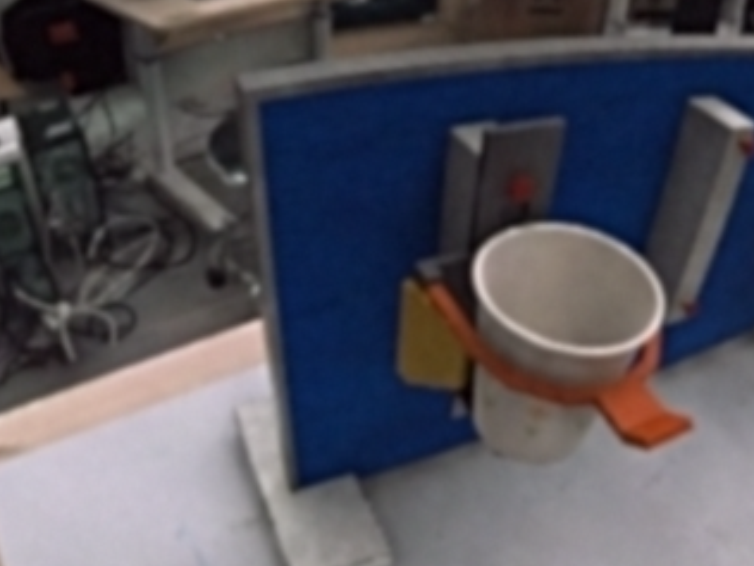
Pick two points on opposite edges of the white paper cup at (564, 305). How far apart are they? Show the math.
True size ≈ 6.8 cm
Edge pixels: (472, 277), (653, 332)
Size in the image = √((653 - 472)² + (332 - 277)²) = 189 px
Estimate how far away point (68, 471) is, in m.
0.438
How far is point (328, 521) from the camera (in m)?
0.385
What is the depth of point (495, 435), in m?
0.265
